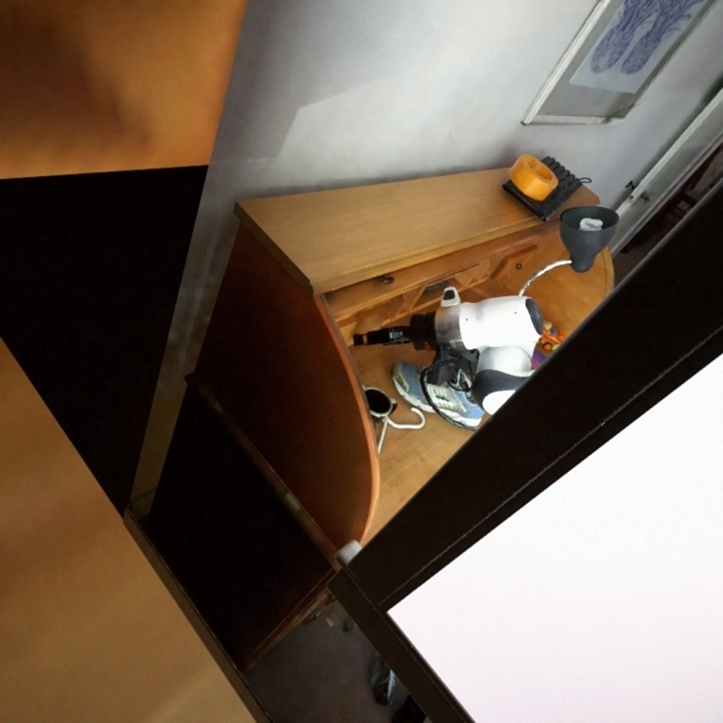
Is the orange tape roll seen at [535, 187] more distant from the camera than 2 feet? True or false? True
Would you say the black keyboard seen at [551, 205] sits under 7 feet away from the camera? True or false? True
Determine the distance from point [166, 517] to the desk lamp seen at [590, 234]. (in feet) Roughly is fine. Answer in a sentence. It's about 4 feet.
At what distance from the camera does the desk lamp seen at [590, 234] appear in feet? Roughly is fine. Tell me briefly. About 4 feet.
